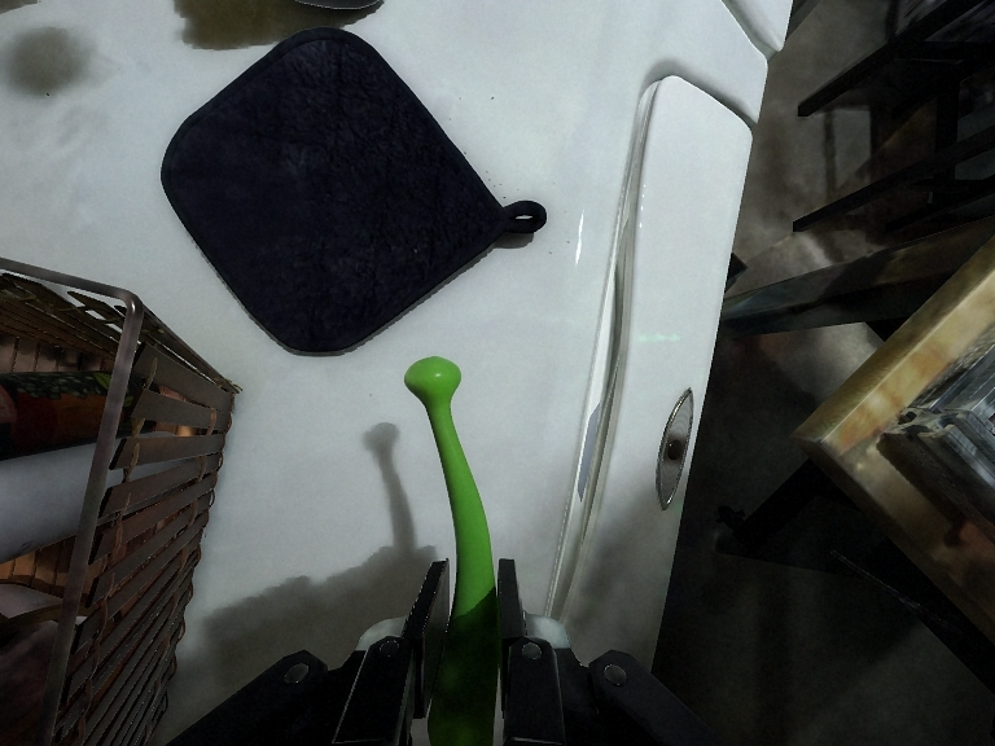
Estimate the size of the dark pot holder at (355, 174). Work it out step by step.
Actual span ~ 16.8 cm
Edges: (243, 71), (424, 295)
Span in pixels = sqrt((424 - 243)**2 + (295 - 71)**2) = 288 px
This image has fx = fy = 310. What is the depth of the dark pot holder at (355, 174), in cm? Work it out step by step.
Distance = focal length * actual span / span in pixels = 310 * 16.8 / 288 = 18.1 cm
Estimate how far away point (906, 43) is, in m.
0.820
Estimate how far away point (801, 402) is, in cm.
109.9
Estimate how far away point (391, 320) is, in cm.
20.1
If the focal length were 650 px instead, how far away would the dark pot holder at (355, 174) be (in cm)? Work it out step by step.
Distance = focal length * actual span / span in pixels = 650 * 16.8 / 288 = 37.9 cm
